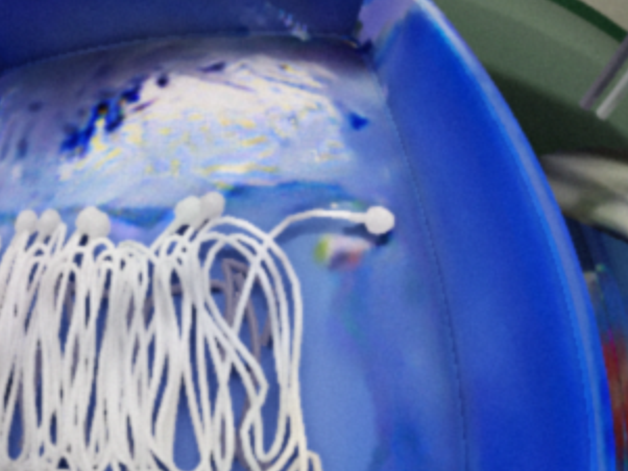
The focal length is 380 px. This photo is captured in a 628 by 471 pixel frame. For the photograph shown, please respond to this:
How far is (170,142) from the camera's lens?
0.23m

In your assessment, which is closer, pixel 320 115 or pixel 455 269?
pixel 455 269

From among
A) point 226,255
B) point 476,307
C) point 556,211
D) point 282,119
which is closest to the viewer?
point 556,211

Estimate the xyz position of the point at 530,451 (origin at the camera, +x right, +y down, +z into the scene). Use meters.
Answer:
(0.096, 0.084, 0.123)

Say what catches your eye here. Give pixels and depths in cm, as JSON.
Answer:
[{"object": "looped white cords", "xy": [46, 359], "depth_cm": 14.1}]

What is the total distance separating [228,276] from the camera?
0.613 ft

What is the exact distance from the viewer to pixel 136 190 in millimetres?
211

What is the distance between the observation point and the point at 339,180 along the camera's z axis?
23.5 cm

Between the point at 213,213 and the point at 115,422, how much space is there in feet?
0.39

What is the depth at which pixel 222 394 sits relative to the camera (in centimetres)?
15.0

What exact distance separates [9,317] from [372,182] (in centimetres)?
22.6

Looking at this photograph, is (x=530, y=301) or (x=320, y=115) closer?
(x=530, y=301)

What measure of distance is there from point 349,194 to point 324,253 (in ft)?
0.15

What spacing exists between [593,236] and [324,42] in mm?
363

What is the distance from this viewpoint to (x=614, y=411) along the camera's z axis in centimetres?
31.2

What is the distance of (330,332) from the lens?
18.5 centimetres

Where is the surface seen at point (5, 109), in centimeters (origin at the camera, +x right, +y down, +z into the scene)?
(-25.9, -12.6, 24.1)

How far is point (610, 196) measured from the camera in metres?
0.32
